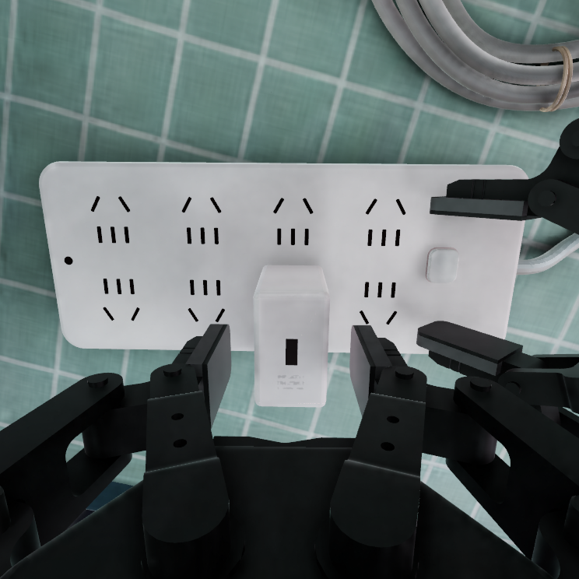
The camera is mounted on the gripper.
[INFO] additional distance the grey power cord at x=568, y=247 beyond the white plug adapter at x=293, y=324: 5.8cm.
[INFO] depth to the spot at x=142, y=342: 20.4cm.
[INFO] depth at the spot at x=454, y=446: 10.5cm.
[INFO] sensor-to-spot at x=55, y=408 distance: 9.5cm.
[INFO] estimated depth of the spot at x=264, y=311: 14.7cm.
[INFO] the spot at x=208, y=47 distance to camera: 19.0cm.
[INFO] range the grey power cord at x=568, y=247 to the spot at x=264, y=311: 16.5cm.
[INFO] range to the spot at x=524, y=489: 8.4cm.
